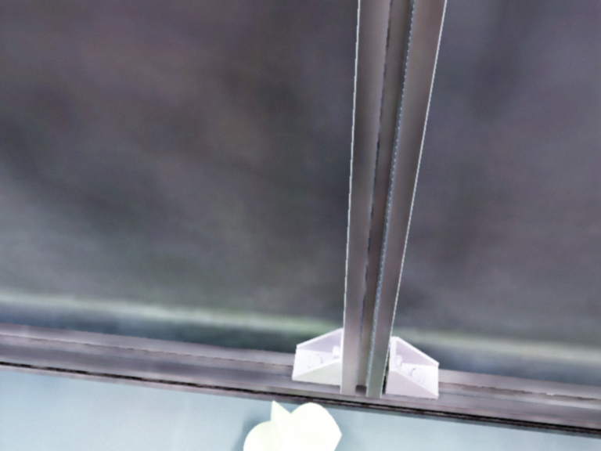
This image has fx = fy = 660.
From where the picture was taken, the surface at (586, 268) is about 26 centimetres away.
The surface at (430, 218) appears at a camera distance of 25 centimetres.
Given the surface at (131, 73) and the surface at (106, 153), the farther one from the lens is the surface at (106, 153).
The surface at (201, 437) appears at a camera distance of 34 centimetres.
